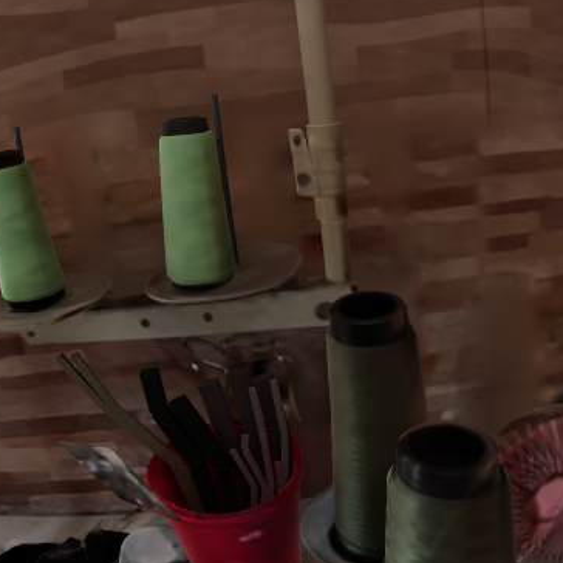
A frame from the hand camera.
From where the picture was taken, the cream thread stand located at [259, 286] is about 15.5 inches away.
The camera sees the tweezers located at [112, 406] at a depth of 16.9 inches.
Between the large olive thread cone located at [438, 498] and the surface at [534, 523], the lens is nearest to the large olive thread cone located at [438, 498].
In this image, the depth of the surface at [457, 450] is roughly 8.7 inches.
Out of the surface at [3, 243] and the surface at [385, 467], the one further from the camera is the surface at [3, 243].
